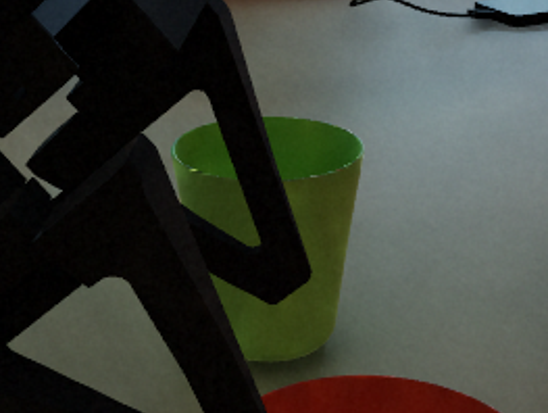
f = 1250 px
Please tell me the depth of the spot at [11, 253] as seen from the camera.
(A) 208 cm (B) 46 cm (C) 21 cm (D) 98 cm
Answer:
C
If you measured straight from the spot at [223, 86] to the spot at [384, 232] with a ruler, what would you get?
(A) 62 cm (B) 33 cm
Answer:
B
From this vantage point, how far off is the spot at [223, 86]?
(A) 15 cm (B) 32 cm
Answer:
B
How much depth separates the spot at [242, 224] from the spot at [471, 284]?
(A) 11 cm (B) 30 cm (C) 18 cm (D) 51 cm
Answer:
A
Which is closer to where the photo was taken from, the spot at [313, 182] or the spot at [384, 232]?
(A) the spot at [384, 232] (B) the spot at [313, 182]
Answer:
B
